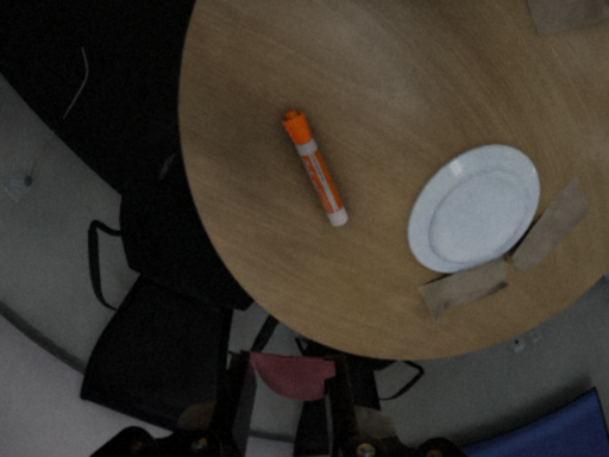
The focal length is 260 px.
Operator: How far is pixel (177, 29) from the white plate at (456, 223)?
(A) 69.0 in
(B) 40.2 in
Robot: B
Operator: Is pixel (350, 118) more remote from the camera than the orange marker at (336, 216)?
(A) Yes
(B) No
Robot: B
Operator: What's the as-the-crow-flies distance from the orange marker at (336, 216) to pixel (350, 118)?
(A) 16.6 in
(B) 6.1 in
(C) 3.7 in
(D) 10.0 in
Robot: C
